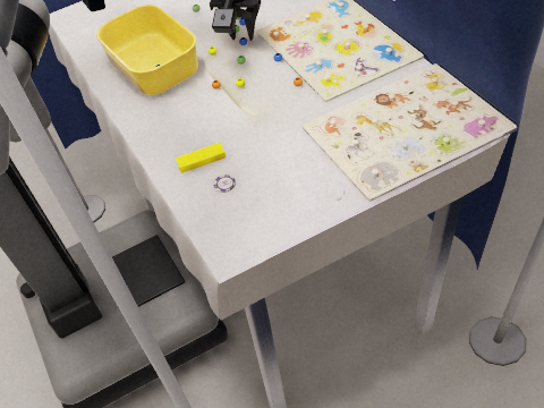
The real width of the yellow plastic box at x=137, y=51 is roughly one hundred seventy-nine millimetres.
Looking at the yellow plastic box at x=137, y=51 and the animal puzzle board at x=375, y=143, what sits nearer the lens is the animal puzzle board.
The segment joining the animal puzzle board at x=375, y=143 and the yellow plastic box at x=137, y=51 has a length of six hundred eighteen millimetres.
